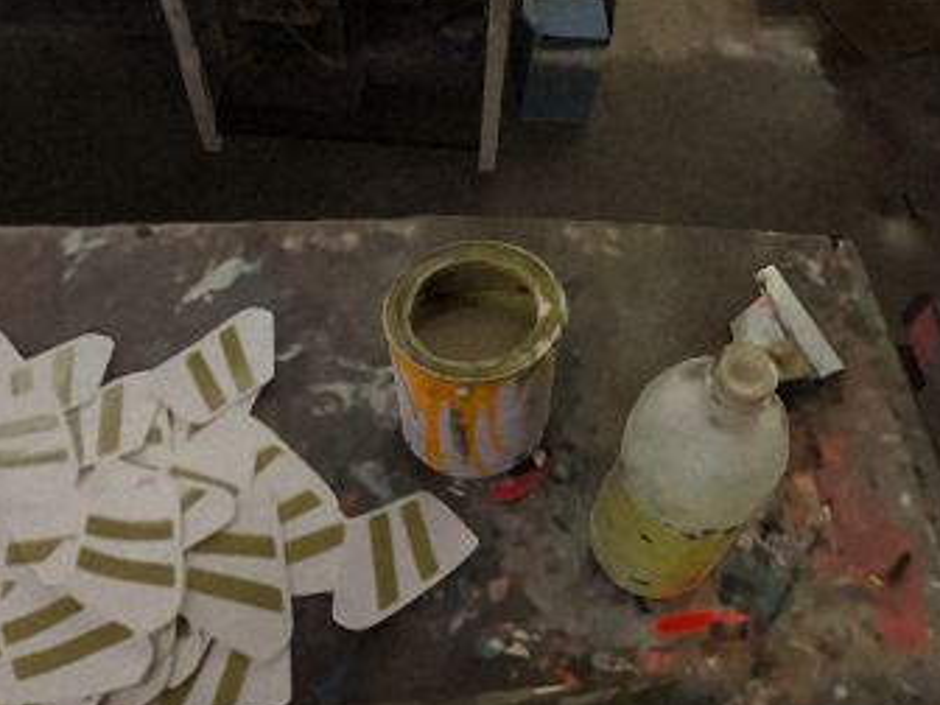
A ruler laid along the open paint can at (454,323) would read about 17 cm.
Relative to the camera, the plastic bottle at (695,449) sits at a depth of 44 cm.
The span of the open paint can at (454,323) from edge to edge is 10 cm.
The distance between the lens and the open paint can at (454,323) is 62 cm.
The camera is separated from the scraper at (823,365) by 69 cm.
